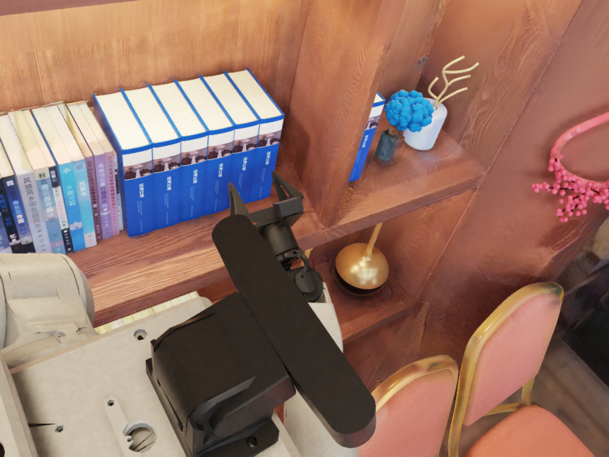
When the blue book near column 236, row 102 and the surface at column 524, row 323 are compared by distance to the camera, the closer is the blue book near column 236, row 102.
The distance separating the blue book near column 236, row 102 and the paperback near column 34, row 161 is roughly 35.9cm.
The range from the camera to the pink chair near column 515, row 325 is 152.3cm.
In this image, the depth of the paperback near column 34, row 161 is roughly 84.9cm.
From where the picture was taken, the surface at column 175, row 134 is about 94.5cm away.
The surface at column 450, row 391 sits 142.0cm from the camera.
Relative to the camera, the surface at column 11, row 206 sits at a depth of 86.5cm.
